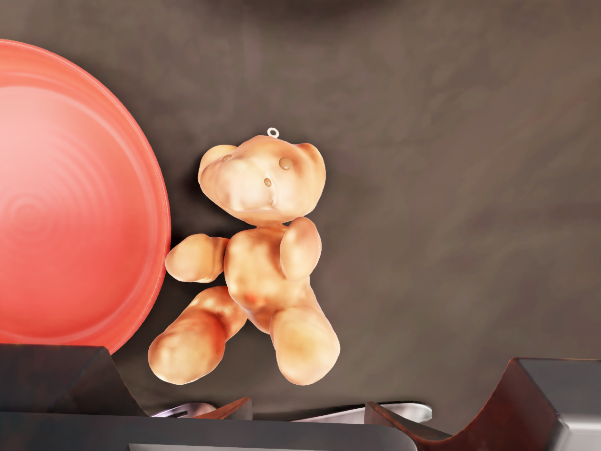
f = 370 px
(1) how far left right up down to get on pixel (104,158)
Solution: Left: 11.7 cm / up: 7.9 cm.
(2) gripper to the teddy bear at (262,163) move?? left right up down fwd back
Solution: Left: 2.2 cm / up: 8.8 cm / forward: 5.1 cm.
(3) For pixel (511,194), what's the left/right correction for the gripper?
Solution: Right: 10.9 cm.
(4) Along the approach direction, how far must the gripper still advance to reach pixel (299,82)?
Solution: 10.6 cm.
